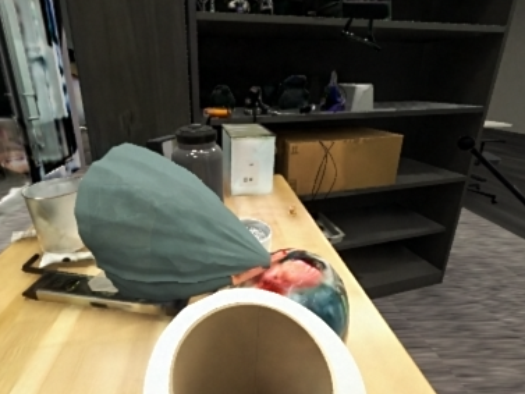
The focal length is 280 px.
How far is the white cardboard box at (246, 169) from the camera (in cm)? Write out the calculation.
Actual size ≈ 15.1 cm
Endpoints: (245, 196), (249, 138)
Size in the image = √((249 - 245)² + (196 - 138)²) = 58 px
Distance = focal length · actual size / size in the image = 280 · 15.1 / 58 = 72.9 cm
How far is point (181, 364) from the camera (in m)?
0.078
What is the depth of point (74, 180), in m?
0.526
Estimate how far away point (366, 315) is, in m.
0.361
